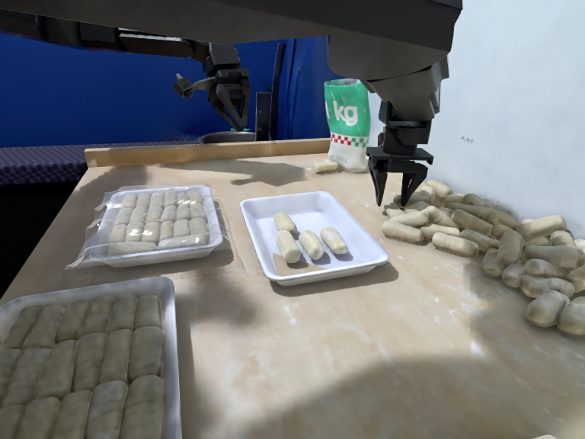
Along the camera's viewing axis, the food packaging at 117,241 is 0.48 metres out.
Along the camera's viewing axis, the surface at 143,296 is 0.39 metres out.
Along the camera's viewing axis, the rounded oblong block at 88,371 is 0.29 metres out.
Along the camera's viewing axis, the dough roll at 513,280 is 0.45 metres out.
Along the camera's viewing axis, the surface at 583,78 is 0.49 metres out.
